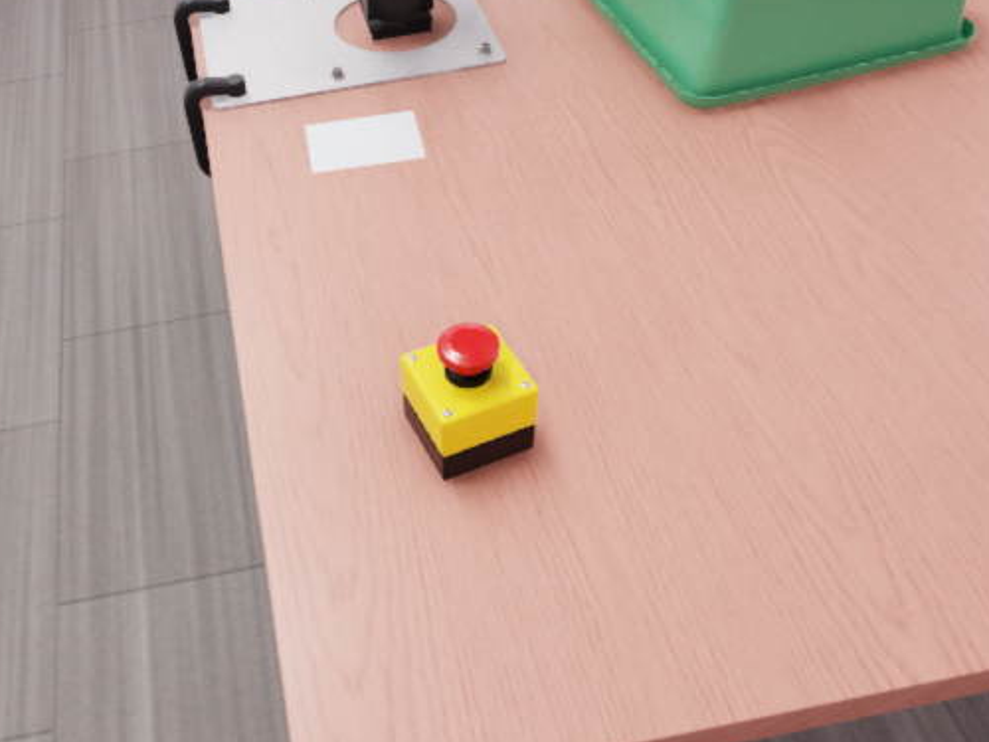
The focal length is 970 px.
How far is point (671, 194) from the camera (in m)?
0.81
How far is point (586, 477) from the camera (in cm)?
63.7
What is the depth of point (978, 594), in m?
0.57
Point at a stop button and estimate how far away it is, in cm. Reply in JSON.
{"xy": [461, 402], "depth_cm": 60.5}
